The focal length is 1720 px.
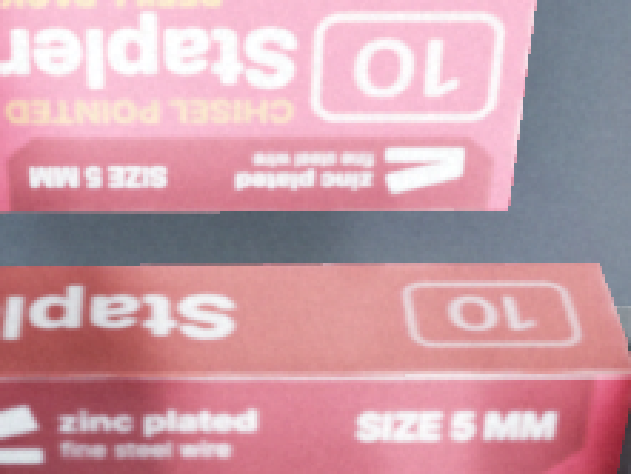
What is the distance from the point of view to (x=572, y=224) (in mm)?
217

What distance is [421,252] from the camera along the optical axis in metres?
0.218

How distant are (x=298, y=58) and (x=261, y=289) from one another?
0.043 m

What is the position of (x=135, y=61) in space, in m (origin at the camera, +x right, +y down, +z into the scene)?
(-0.016, -0.016, 0.155)

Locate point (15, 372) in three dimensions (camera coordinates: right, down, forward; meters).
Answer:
(-0.019, 0.009, 0.109)

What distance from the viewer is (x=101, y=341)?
0.112 meters

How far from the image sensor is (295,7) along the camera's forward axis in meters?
0.153

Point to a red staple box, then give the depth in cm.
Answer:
[75,438], 11.2 cm

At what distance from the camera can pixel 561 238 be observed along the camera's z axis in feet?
0.717

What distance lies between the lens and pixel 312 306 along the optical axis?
11.6 cm

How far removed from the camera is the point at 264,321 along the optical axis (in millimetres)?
115

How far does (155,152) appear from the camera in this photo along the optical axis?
0.161m

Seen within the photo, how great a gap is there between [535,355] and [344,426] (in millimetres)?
13
